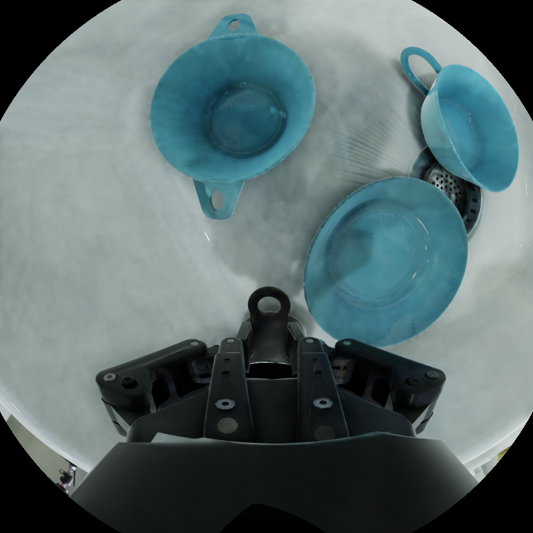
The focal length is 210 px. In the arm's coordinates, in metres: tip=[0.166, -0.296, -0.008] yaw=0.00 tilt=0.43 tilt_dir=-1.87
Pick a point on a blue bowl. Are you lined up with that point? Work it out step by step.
Blue bowl: pixel (400, 250)
Going straight down, the gripper lands at: (276, 289)
Gap right in the image ≈ 0.114 m
Gap up in the image ≈ 0.049 m
Image right, in the arm's axes = (cos(yaw), sin(yaw)) = (cos(0.00), sin(0.00)) = (1.000, 0.000)
Image up, in the arm's axes = (-sin(yaw), cos(yaw)) = (0.000, 1.000)
Move = gap right × image right + gap up × image up = 0.114 × (1.000, 0.000) + 0.049 × (0.000, 1.000) = (0.114, 0.049) m
Target = tip + move = (0.166, -0.296) + (0.114, 0.049) = (0.280, -0.247) m
Length of the move = √(0.114² + 0.049²) = 0.124 m
Lined up (within 0.02 m)? 0.124 ≥ 0.02, so no
